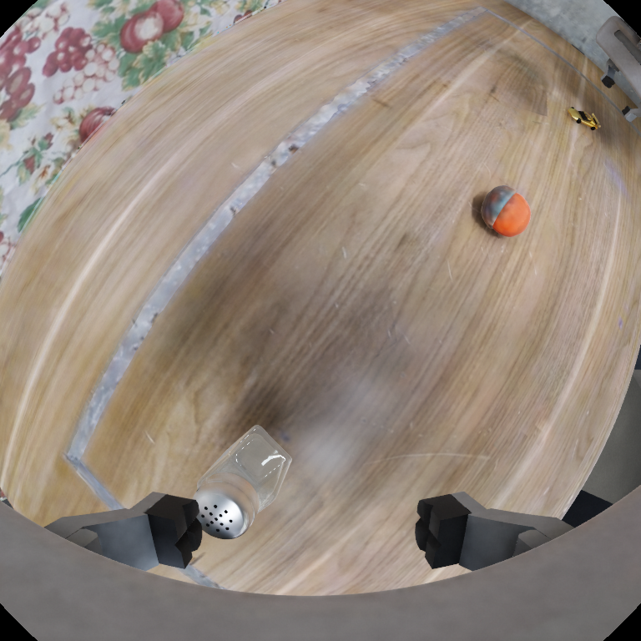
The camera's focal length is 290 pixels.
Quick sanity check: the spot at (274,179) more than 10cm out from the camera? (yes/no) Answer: Yes
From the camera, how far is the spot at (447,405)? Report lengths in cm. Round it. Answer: 21cm
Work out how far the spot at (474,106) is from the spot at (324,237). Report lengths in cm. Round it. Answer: 26cm
